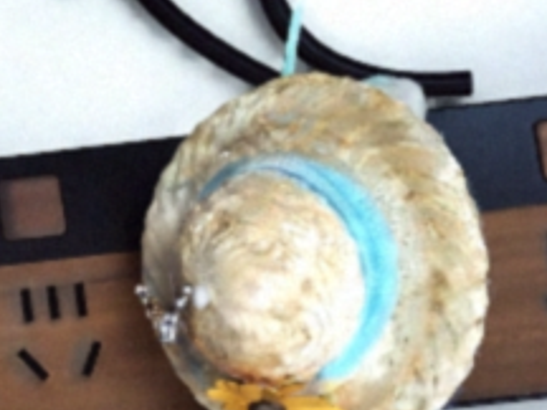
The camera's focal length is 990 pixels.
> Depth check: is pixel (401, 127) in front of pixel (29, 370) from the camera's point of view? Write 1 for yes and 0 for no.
1
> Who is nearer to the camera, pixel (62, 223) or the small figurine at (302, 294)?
the small figurine at (302, 294)
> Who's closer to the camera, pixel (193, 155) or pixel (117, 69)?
pixel (193, 155)
